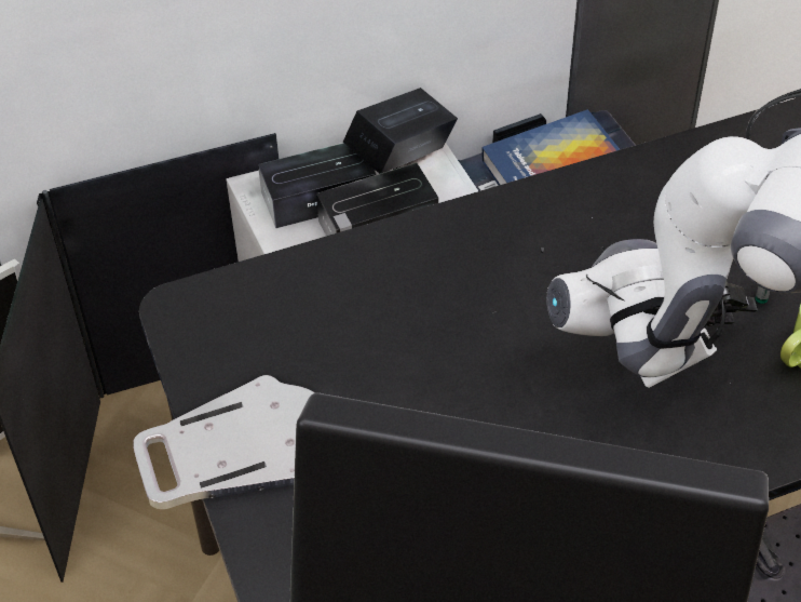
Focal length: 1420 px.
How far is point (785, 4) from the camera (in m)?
2.93
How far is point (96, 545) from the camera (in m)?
2.82
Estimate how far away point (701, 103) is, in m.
3.06
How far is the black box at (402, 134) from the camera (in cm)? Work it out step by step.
True span: about 12.5 cm
Opposite edges: (387, 99), (413, 160)
Span in the image = sqrt((413 - 387)^2 + (160 - 99)^2) = 66 px
Distance from the camera = focal length * true span / span in the image = 1420 * 12.5 / 66 = 268.9 cm
